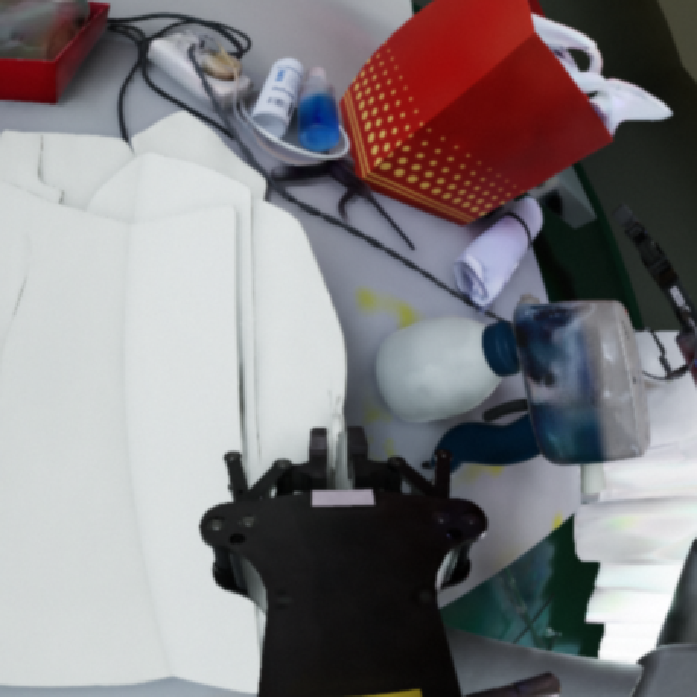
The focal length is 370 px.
| the plastic bag at (46,22) depth estimate (cm) | 15.4 |
| the red tray box at (35,73) depth estimate (cm) | 17.0 |
| the red gift bag at (434,114) depth estimate (cm) | 29.5 |
